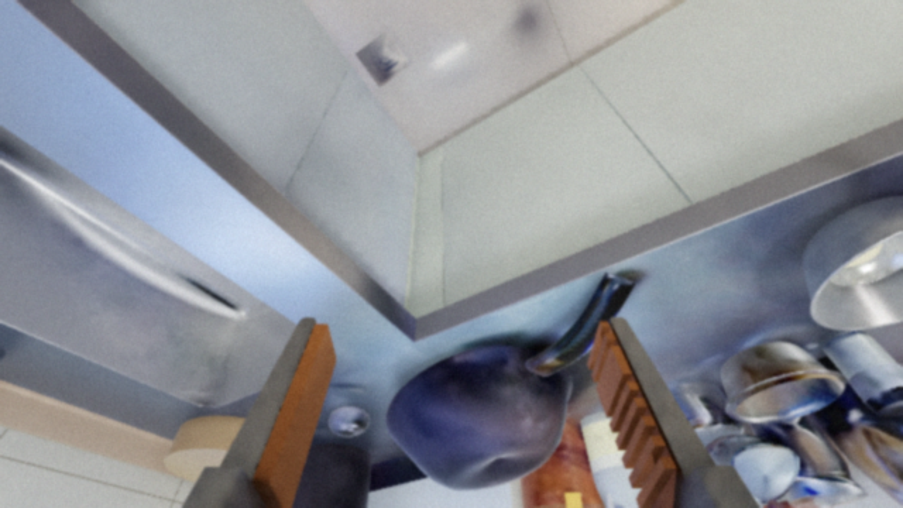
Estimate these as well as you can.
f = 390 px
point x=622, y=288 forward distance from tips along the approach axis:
0.308 m
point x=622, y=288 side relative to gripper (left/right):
right
